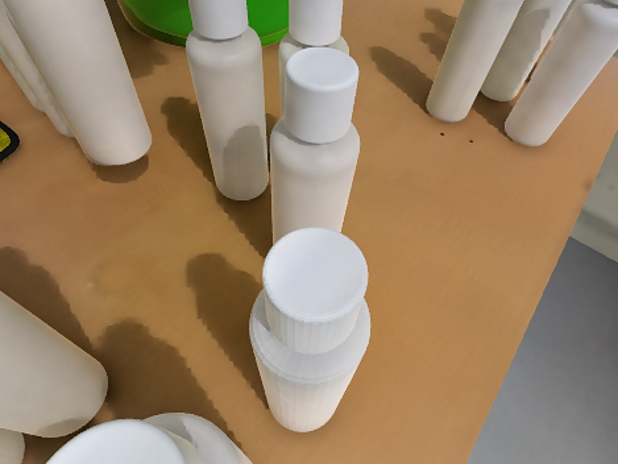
**The point at column 50, row 199 and the white plastic bottle at pixel column 71, row 56: which is further from the camera?**
The point at column 50, row 199

**Depth of the point at column 144, row 178 minus depth of the point at column 95, row 364? Round it.**
Approx. 3 in

**Where along the depth axis is the point at column 169, row 390, counting from the camera? Round it.**
Approx. 7 in

**Measure the point at column 169, row 390 to the point at column 186, row 11, straight line. Round it.**
Approx. 12 in

**Depth reading at the point at column 269, row 29? Round it.**
Approx. 14 in

**What's the range from the camera to the point at column 186, row 11? Round it.**
Approx. 12 in

